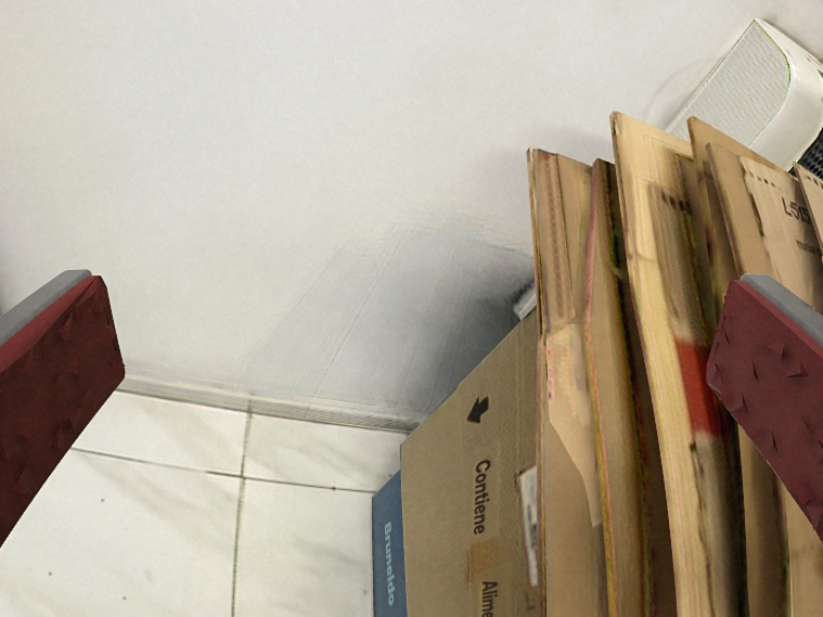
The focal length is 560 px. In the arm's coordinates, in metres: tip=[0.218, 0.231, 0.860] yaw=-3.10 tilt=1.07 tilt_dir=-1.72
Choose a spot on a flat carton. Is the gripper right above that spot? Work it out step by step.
Flat carton: at (569, 560)
Going straight down, the gripper lands at: (243, 613)
Error right in the picture ≈ 0.140 m
Error up in the picture ≈ 0.002 m
Picture right, in the arm's axes = (cos(yaw), sin(yaw)) = (cos(-3.10), sin(-3.10)) = (-0.999, -0.042)
Picture up, in the arm's axes = (-sin(yaw), cos(yaw)) = (0.042, -0.999)
Move = error right × picture right + error up × picture up = 0.140 × (-0.999, -0.042) + 0.002 × (0.042, -0.999) = (-0.140, -0.008) m
Target = tip + move = (0.218, 0.231) + (-0.140, -0.008) = (0.078, 0.223) m
Distance to move = √((-0.140)² + (-0.008)²) = 0.140 m
Lined up (within 0.02 m)? 0.140 ≥ 0.02, so no
